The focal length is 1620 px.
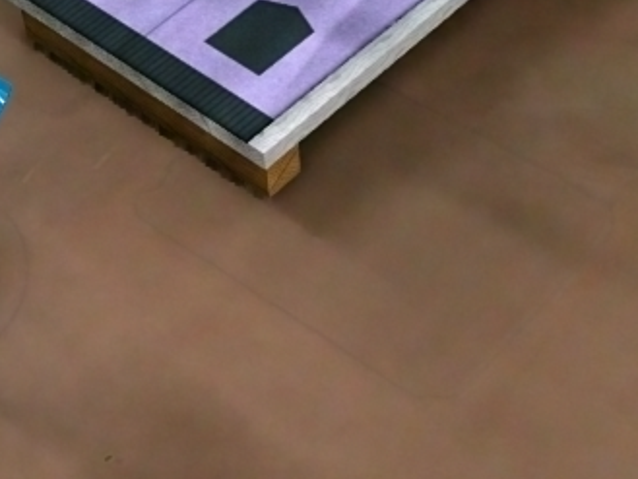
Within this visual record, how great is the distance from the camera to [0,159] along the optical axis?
1453 mm

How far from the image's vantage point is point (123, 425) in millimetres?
1269

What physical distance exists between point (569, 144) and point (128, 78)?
386 mm

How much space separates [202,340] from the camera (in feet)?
4.33

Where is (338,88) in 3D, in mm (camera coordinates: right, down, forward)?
(16, -126, 1369)

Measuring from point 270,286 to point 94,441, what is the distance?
8.00 inches

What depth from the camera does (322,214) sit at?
140.0 cm

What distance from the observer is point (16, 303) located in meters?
1.35

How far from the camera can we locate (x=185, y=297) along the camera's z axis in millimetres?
1348

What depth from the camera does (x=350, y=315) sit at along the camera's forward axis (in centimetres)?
133.1

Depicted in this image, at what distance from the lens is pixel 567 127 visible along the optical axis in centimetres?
145.4

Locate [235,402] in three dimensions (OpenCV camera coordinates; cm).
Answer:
(-6.6, 12.9, 128.0)

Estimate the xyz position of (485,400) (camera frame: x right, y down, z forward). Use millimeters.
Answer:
(129, 125, 1275)

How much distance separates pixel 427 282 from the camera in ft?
4.43
